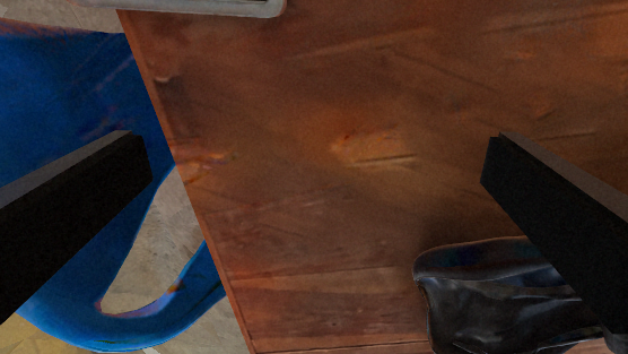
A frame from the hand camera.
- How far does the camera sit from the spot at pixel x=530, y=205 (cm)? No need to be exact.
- 6 cm
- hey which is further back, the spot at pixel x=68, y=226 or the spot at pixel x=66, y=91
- the spot at pixel x=66, y=91
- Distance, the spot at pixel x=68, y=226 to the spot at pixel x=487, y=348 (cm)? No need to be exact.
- 32 cm
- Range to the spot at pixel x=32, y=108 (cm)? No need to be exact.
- 30 cm
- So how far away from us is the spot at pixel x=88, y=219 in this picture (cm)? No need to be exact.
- 6 cm
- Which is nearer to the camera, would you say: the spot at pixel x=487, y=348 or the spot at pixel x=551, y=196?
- the spot at pixel x=551, y=196
